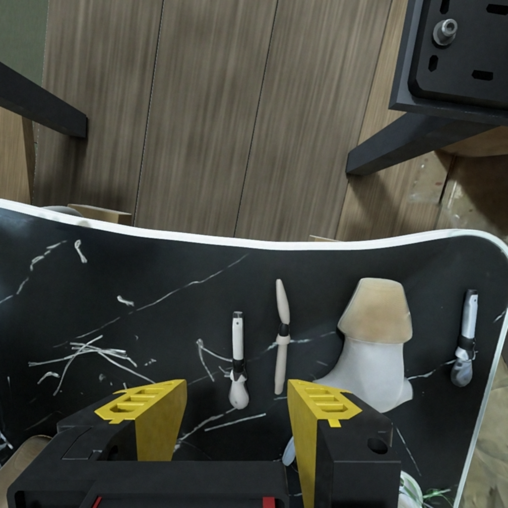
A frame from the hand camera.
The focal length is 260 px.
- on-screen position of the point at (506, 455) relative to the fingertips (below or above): Below.
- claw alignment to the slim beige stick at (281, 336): 3 cm right / 0 cm up.
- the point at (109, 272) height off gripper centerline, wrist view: 5 cm up.
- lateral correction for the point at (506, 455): Right.
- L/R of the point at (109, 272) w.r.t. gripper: Left.
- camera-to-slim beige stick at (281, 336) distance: 21 cm.
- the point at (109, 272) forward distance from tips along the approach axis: 7 cm.
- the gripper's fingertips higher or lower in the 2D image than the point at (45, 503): Higher.
